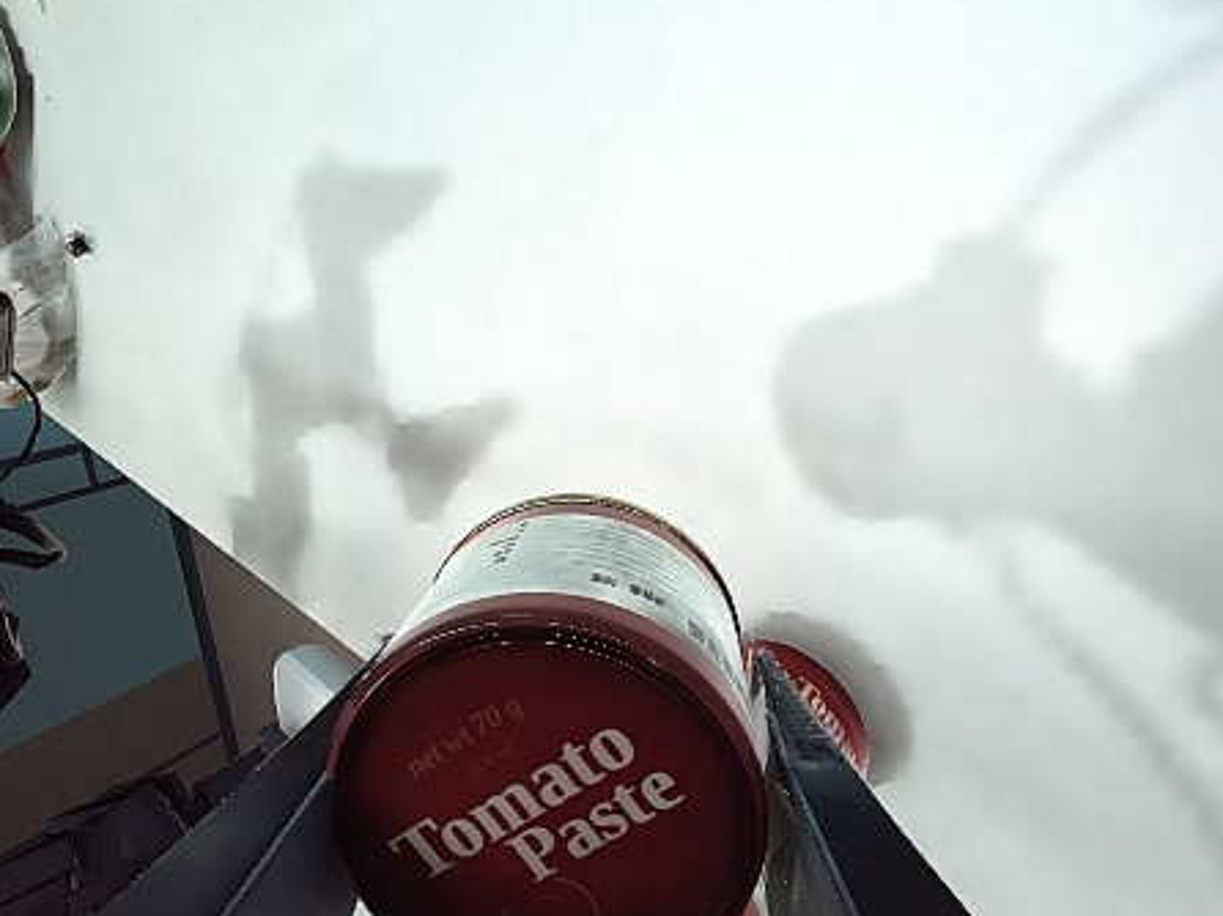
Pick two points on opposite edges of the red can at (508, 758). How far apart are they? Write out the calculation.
Actual size ~ 4.9 cm
Edge pixels: (332, 787), (753, 719)
Apparent size = sqrt((753 - 332)**2 + (787 - 719)**2) = 426 px
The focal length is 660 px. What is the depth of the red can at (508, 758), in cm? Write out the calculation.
Distance = focal length * actual size / apparent size = 660 * 4.9 / 426 = 7.6 cm
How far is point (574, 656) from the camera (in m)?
0.072
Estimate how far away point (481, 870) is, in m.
0.078
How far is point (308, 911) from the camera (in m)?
0.074
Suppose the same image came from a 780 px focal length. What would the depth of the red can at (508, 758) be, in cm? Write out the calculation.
Distance = focal length * actual size / apparent size = 780 * 4.9 / 426 = 9.0 cm
